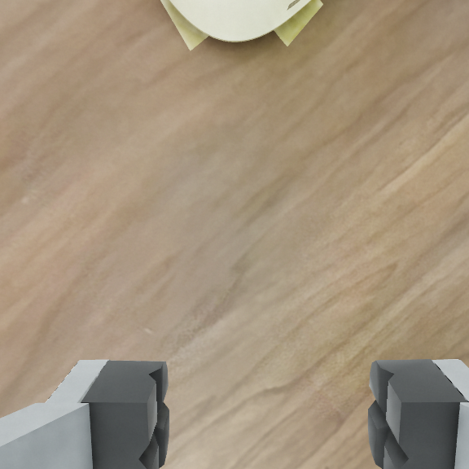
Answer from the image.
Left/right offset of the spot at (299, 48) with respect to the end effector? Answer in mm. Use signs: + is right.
32
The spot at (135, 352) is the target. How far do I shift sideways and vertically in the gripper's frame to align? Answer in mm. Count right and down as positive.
(-82, 97)
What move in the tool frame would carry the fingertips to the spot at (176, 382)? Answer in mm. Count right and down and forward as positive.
(-54, 118, 237)
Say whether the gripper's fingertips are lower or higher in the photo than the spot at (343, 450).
higher
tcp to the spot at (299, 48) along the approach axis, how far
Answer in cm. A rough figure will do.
28
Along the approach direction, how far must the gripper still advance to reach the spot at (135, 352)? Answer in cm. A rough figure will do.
24
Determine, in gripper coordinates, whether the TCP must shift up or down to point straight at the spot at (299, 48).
up
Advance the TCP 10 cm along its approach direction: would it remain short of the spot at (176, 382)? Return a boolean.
true
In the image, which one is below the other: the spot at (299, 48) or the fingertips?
the fingertips
